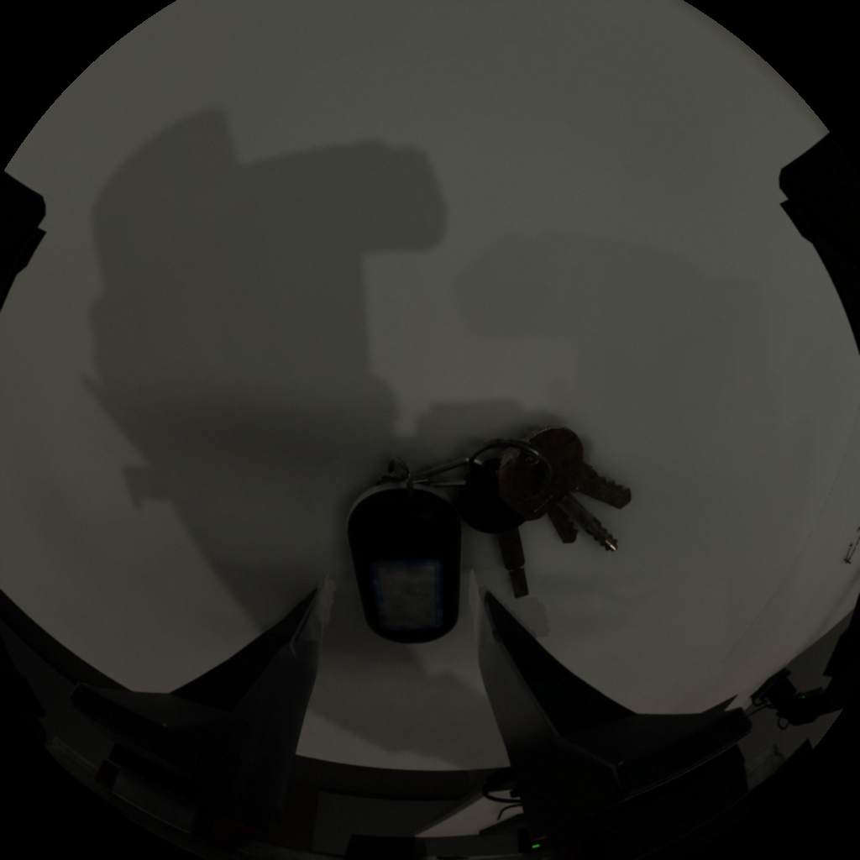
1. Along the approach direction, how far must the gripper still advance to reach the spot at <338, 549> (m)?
approximately 0.02 metres
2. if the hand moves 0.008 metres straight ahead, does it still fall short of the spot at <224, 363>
yes
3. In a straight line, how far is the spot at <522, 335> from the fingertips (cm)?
approximately 9 centimetres
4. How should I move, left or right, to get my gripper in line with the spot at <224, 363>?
left
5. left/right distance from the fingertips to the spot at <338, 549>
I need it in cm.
2 centimetres left
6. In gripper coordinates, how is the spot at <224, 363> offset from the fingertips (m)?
0.05 metres left, 0.07 metres up, 0.02 metres forward
